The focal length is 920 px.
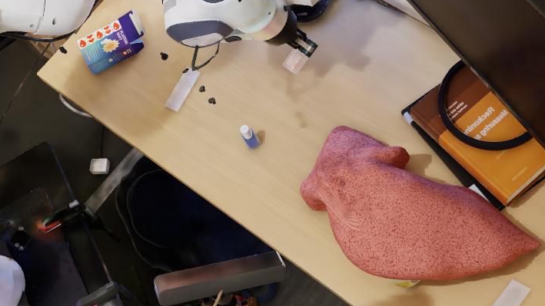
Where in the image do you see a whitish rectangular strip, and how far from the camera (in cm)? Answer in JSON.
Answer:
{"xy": [510, 301], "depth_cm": 158.0}

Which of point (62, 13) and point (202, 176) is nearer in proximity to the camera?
point (62, 13)

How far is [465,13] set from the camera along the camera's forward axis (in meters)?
1.505

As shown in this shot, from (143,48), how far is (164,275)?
34.59 inches

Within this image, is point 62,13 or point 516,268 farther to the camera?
point 516,268

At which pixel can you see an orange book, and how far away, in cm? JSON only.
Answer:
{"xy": [516, 175], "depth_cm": 160.8}

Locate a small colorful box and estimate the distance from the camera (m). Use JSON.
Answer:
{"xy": [101, 57], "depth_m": 1.973}

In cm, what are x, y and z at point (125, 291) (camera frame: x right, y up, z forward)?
(-27.1, -25.6, 172.1)

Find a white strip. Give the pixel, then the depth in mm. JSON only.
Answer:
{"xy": [184, 91], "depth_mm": 1923}

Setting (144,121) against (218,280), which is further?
(144,121)

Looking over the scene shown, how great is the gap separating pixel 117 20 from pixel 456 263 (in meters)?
0.926

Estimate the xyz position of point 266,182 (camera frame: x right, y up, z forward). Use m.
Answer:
(-0.012, -0.058, 1.792)

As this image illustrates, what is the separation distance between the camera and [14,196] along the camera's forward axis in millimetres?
1867

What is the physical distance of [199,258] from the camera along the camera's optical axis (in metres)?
2.422

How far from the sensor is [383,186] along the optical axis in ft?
5.046

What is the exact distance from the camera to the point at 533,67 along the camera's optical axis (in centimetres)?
139.1

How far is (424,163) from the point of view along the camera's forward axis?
1728 millimetres

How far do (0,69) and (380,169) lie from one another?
1851 mm

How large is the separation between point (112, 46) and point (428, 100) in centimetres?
69.8

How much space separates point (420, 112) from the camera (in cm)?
170.4

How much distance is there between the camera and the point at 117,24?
1999mm
